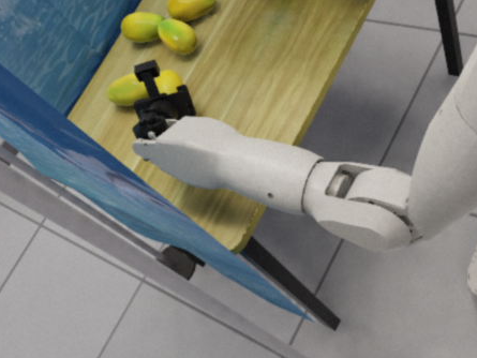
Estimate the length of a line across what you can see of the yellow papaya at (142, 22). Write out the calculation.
Real size ≈ 6.9 cm
Endpoints: (140, 42), (144, 12)
Apparent size = √((144 - 140)² + (42 - 12)²) = 30 px
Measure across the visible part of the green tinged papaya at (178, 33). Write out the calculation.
Real size ≈ 6.6 cm
Endpoints: (167, 46), (188, 24)
Apparent size = √((188 - 167)² + (46 - 24)²) = 30 px
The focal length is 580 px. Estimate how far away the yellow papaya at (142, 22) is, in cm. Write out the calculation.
Depth = focal length · real size / apparent size = 580 · 6.9 / 30 = 133.4 cm
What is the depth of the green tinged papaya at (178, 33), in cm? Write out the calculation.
Depth = focal length · real size / apparent size = 580 · 6.6 / 30 = 127.6 cm
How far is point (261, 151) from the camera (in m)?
0.903
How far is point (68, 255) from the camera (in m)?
2.211
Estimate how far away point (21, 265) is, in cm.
228.9
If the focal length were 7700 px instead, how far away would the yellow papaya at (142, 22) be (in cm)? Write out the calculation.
Depth = focal length · real size / apparent size = 7700 · 6.9 / 30 = 1771.0 cm
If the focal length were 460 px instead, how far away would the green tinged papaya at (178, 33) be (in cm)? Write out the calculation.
Depth = focal length · real size / apparent size = 460 · 6.6 / 30 = 101.2 cm
